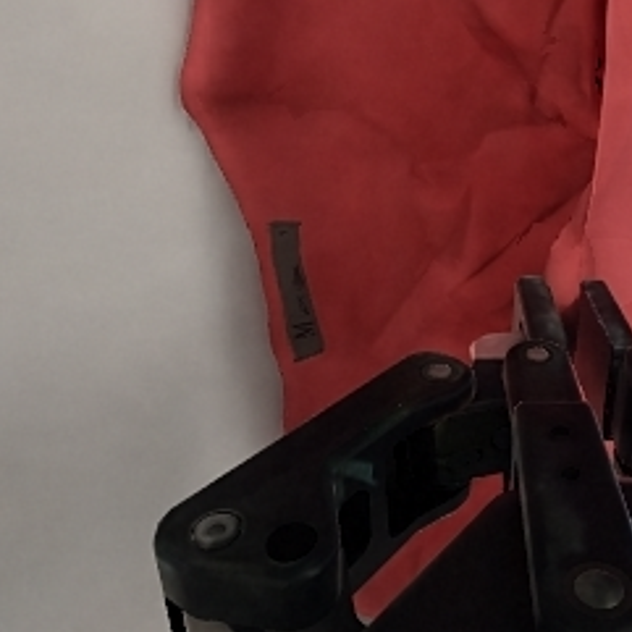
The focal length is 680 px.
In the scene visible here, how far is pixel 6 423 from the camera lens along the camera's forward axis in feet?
0.865

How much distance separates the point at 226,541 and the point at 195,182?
197mm

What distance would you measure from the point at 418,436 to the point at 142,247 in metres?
0.172

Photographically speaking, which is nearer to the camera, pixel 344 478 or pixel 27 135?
pixel 344 478

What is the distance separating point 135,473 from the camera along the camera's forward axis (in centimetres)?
29.1

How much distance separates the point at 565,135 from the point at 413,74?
0.096m

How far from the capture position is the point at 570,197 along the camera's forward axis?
0.340 metres

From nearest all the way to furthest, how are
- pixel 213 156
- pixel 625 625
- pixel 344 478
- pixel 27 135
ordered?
pixel 625 625 → pixel 344 478 → pixel 27 135 → pixel 213 156

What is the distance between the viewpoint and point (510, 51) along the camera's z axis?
0.986ft

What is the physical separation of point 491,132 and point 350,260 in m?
0.093

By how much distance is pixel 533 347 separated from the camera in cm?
12.1

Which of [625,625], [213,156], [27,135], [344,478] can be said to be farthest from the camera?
[213,156]

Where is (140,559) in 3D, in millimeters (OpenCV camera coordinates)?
(-69, 99, 305)

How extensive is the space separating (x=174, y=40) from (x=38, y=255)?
0.087 m

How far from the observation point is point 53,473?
27.7 cm

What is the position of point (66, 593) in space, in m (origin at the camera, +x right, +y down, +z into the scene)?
(-0.093, 0.107, 0.295)

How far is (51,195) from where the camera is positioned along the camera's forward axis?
0.805 ft

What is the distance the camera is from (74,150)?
0.244 m

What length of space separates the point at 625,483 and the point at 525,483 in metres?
0.018

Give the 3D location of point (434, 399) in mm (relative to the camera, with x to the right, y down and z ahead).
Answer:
(20, 14, 111)

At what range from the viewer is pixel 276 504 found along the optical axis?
9.1 cm

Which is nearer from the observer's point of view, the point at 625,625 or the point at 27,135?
the point at 625,625
